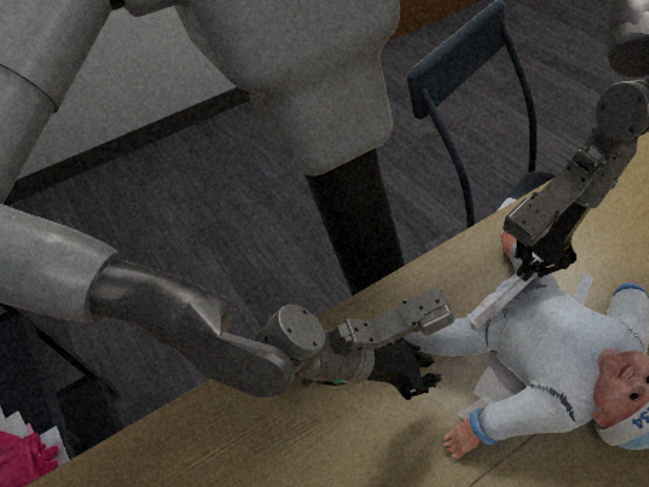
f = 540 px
Straight-line distance, the dark blue-grey chair near (444, 80) to the baby doll near (599, 369)?
[A] 62.7 inches
[B] 33.7 inches
Answer: [B]
What's the camera depth reading for the baby doll near (599, 369)?
[A] 47.3 inches
[B] 90.9 inches
[C] 24.6 inches
[D] 12.8 inches
Answer: [C]
Under 77 inches from the camera, the dark blue-grey chair near (444, 80)?
[A] Yes
[B] No
Answer: [A]
Depth reading at the spot at (201, 332)?
[A] 21.5 inches
[B] 12.3 inches
Answer: [A]
How far from the camera would you say the spot at (90, 34) is?
[A] 27.0 inches
[B] 62.4 inches
[C] 41.0 inches
[D] 17.7 inches
Answer: [A]
Looking at this photo, is the spot at (538, 430) farther from the camera than the spot at (503, 124)?
[A] Yes
[B] No
Answer: [B]
what depth is the spot at (30, 289) at
[A] 111.6 inches
[B] 22.2 inches
[C] 65.2 inches
[D] 38.1 inches
Answer: [B]
